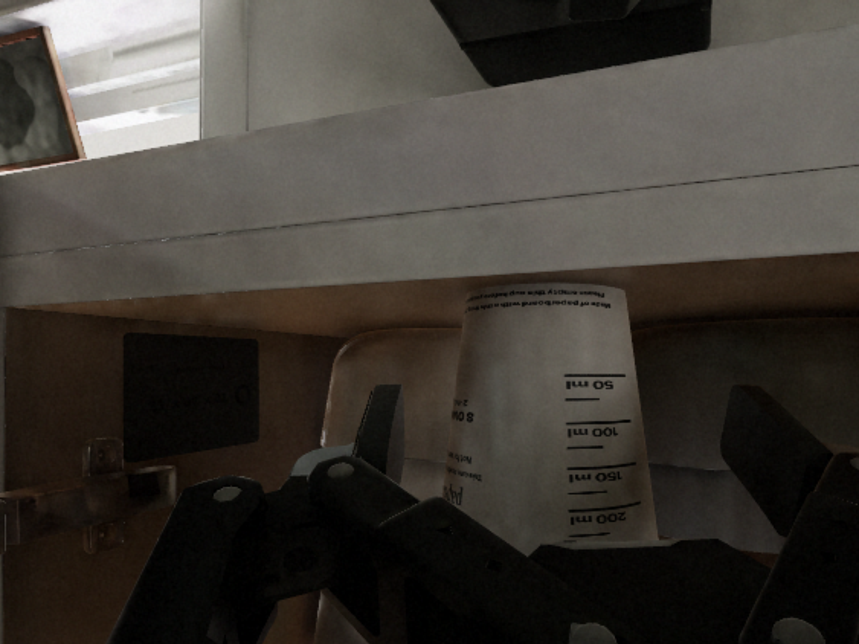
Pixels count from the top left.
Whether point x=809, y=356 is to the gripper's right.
yes
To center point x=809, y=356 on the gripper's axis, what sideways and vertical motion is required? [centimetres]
12 right and 2 down
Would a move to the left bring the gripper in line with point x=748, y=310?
no
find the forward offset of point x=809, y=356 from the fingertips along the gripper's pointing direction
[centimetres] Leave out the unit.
7
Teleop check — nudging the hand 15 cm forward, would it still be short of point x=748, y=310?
no
